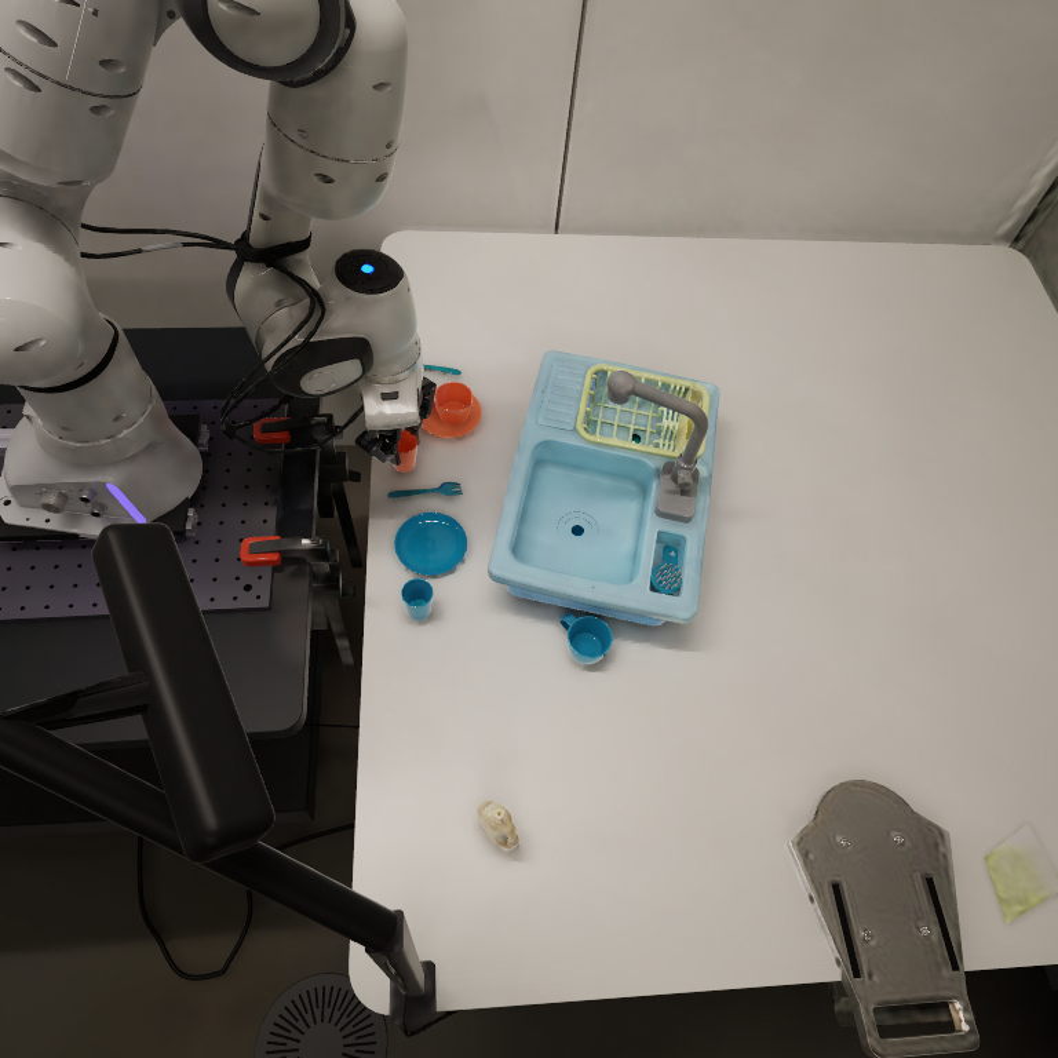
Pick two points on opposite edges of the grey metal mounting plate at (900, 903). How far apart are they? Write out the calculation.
Real size ≈ 16.2 cm
Opposite edges: (819, 928), (957, 908)
Size in pixels = √((957 − 819)² + (928 − 908)²) = 139 px
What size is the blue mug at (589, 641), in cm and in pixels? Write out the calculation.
Real size ≈ 6.2 cm
Opposite edges: (582, 617), (596, 661)
Size in pixels = √((596 − 582)² + (661 − 617)²) = 46 px
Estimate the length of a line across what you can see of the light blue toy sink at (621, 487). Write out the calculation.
Real size ≈ 26.8 cm
Opposite edges: (512, 464), (709, 506)
Size in pixels = √((709 − 512)² + (506 − 464)²) = 201 px
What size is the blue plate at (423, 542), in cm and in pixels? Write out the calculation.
Real size ≈ 10.0 cm
Opposite edges: (393, 544), (467, 544)
Size in pixels = 467 − 393 = 74 px
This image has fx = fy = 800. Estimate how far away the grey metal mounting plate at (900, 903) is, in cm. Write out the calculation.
Depth = focal length × real size ÷ size in pixels = 800 × 16.2 ÷ 139 = 93.2 cm
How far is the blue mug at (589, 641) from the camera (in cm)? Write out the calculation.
Depth = focal length × real size ÷ size in pixels = 800 × 6.2 ÷ 46 = 107.8 cm
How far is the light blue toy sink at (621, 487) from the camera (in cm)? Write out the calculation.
Depth = focal length × real size ÷ size in pixels = 800 × 26.8 ÷ 201 = 106.7 cm
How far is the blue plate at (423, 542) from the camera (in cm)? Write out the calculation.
Depth = focal length × real size ÷ size in pixels = 800 × 10.0 ÷ 74 = 108.1 cm
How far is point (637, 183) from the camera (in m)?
1.39
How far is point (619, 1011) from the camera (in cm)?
141.3
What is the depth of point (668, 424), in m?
1.18
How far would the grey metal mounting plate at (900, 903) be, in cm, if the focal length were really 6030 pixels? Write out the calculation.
Depth = focal length × real size ÷ size in pixels = 6030 × 16.2 ÷ 139 = 702.8 cm
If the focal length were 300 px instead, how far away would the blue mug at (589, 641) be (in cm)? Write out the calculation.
Depth = focal length × real size ÷ size in pixels = 300 × 6.2 ÷ 46 = 40.4 cm
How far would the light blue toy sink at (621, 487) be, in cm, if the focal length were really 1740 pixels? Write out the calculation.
Depth = focal length × real size ÷ size in pixels = 1740 × 26.8 ÷ 201 = 232.0 cm
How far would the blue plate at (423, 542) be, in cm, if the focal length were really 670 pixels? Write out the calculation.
Depth = focal length × real size ÷ size in pixels = 670 × 10.0 ÷ 74 = 90.5 cm
